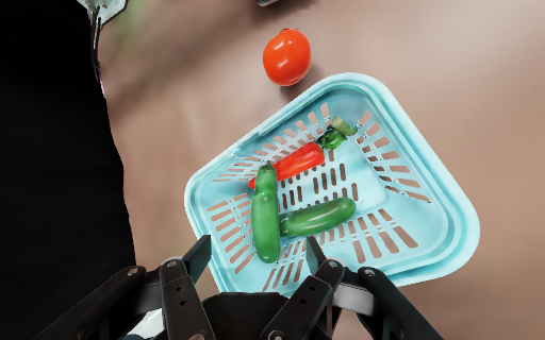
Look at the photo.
Relative to my gripper, is the carrot on the left or the right?
(1) left
(2) right
(2)
Identify whether the tomato is left or right of the gripper in the image.
(1) right
(2) left
(1)
how far r the fingers from point (375, 199)
(1) 34.4 centimeters
(2) 22.2 centimeters
(2)
how far left-right is the green cucumber at (266, 192) relative to the hand
right: 0.3 centimeters
For alignment with point (332, 137), would you move the gripper left or right?
(1) right
(2) left
(1)
I need to line up with point (320, 62). How far sideways?
(1) left: 10.4 centimeters
(2) right: 10.4 centimeters
(2)
How far is the green cucumber at (266, 192) displaced vertically from the end effector's aim, in the end effector frame?
(1) up: 2.4 centimeters
(2) down: 2.4 centimeters
(1)
